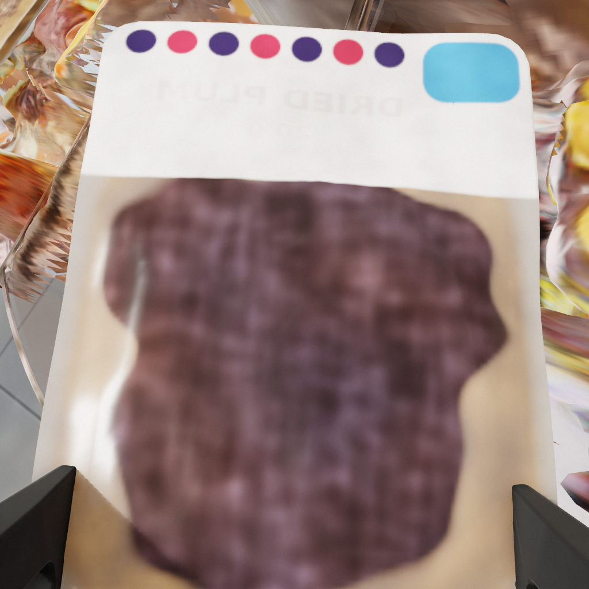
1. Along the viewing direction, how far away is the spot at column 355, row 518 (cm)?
about 10.3cm
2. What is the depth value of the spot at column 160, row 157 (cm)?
about 12.4cm
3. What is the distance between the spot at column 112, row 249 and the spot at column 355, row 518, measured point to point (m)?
about 0.058m
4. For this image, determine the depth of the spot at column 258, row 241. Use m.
about 0.116m
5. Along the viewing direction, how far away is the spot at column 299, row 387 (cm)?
about 10.9cm
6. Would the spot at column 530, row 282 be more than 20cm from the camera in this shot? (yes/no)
no
